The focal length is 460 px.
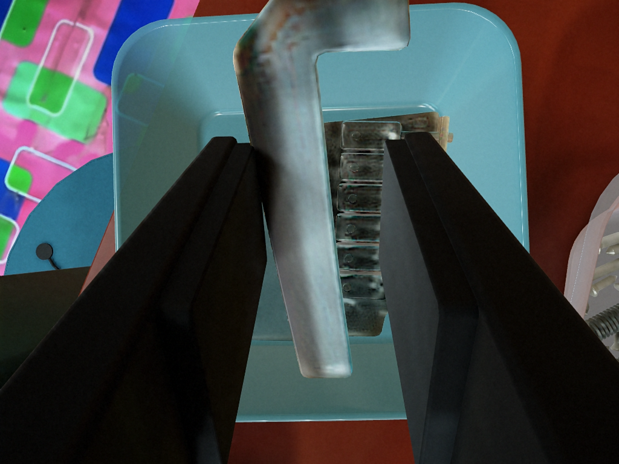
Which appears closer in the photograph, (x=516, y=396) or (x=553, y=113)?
(x=516, y=396)

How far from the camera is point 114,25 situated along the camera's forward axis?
3.442 ft

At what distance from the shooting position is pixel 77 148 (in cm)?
104.9

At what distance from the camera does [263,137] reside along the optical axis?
0.07 meters

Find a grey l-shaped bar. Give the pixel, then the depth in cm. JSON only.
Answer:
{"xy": [304, 246], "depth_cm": 7.8}

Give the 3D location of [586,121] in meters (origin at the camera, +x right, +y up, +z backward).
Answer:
(0.105, 0.042, -0.176)

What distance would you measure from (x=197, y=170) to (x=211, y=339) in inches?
1.00

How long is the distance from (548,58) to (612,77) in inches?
0.97

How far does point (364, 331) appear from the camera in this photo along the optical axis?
173 mm

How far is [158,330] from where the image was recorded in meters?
0.04

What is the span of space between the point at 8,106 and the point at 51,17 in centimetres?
22.4

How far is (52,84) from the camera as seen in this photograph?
1052mm

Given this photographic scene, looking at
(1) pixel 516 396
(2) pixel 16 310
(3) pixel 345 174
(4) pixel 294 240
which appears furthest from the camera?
(2) pixel 16 310

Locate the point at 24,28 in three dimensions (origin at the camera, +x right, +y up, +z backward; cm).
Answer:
(-64.8, 46.4, -105.5)

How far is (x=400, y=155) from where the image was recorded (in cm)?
6.5

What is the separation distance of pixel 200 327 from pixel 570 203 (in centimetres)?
17.4

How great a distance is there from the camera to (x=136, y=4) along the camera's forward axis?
1048 mm

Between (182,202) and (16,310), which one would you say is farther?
(16,310)
